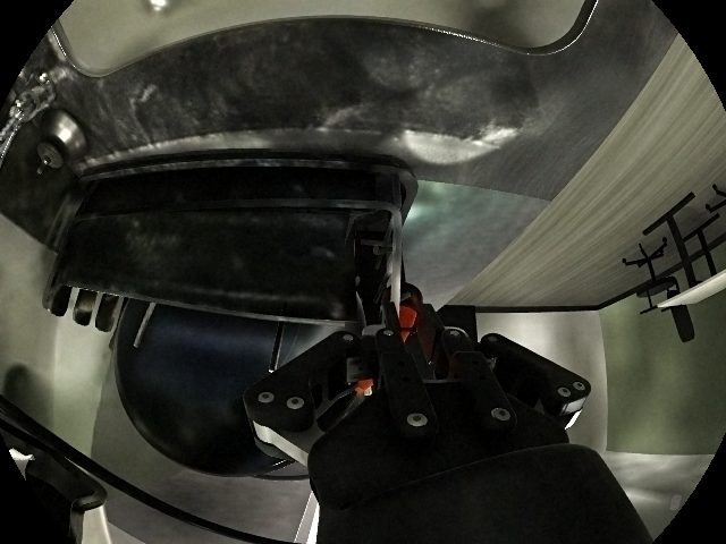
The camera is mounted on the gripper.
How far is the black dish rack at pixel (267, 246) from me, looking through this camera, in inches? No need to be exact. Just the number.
8

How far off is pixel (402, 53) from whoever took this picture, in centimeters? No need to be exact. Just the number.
14

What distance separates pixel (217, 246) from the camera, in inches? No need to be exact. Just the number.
8

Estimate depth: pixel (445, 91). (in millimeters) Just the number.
160

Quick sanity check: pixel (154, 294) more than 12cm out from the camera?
Yep.

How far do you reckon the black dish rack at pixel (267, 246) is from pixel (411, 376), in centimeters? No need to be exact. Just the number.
16

